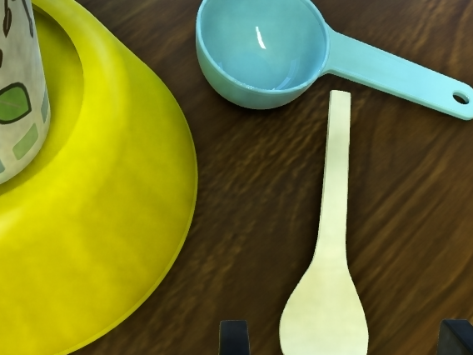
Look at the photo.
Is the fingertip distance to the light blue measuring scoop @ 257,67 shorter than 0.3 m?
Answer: Yes
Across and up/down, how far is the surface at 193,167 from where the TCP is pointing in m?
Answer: Left: 0.044 m / up: 0.029 m
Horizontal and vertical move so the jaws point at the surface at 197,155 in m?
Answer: Left: 0.042 m / up: 0.033 m
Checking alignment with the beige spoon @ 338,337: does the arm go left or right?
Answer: Right
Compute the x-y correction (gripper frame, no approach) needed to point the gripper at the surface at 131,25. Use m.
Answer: Left: 0.076 m / up: 0.093 m
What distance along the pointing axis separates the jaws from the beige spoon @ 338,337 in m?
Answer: 0.081 m
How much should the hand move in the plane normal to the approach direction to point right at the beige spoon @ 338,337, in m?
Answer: Right: 0.017 m / down: 0.036 m
